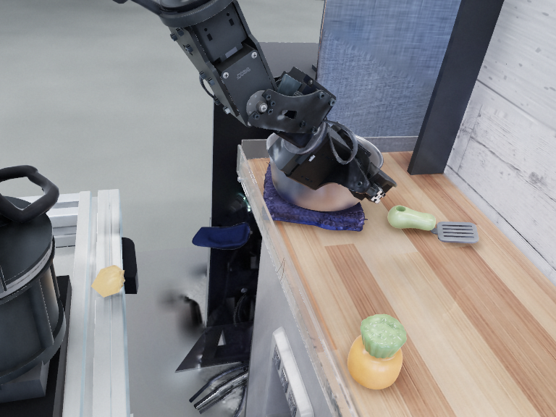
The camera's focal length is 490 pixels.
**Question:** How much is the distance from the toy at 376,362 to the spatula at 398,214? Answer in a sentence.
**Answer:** My estimate is 19.5 centimeters.

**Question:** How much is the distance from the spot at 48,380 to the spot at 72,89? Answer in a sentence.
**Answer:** My estimate is 184.7 centimeters.

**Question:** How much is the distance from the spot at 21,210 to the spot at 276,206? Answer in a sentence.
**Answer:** My estimate is 24.4 centimeters.

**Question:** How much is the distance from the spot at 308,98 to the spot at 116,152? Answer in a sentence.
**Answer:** My estimate is 136.3 centimeters.

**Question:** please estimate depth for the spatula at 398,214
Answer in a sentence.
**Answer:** It's roughly 49.4 centimeters from the lens.

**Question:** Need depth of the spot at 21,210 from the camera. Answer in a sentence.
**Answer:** I'd estimate 29.7 centimeters.

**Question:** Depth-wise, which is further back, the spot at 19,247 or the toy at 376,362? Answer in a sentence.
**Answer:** I'd go with the toy at 376,362.

